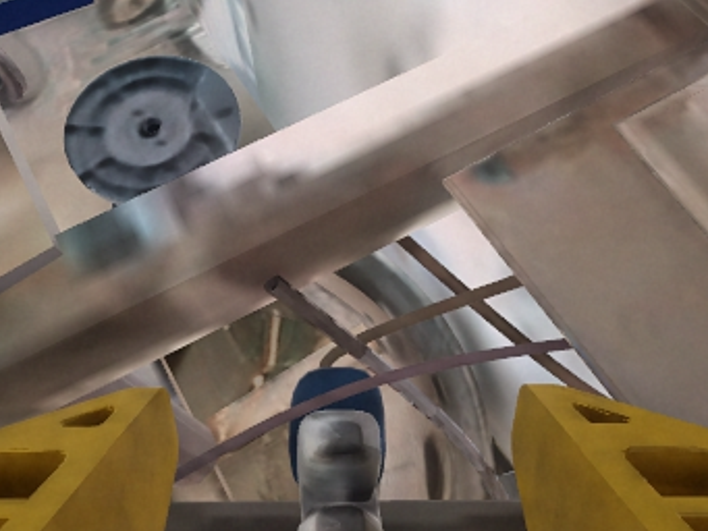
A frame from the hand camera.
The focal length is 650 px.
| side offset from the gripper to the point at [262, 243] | left by 0.017 m |
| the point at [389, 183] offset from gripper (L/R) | right by 0.010 m |
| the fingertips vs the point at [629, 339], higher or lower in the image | lower |
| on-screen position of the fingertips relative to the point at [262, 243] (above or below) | below |
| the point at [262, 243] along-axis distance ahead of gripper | 0.046 m |
